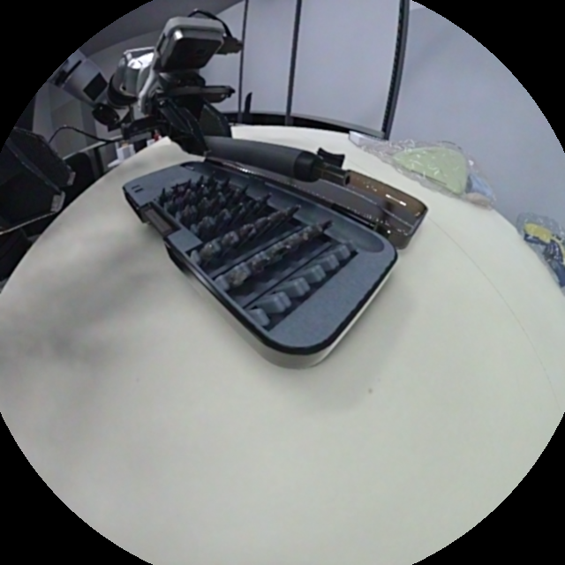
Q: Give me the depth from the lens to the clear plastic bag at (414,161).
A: Approximately 27.4 cm.
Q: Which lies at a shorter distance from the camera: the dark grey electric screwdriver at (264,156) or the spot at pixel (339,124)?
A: The dark grey electric screwdriver at (264,156).
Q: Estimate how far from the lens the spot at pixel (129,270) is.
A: Approximately 9.1 cm.
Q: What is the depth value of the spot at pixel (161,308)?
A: Approximately 7.8 cm.
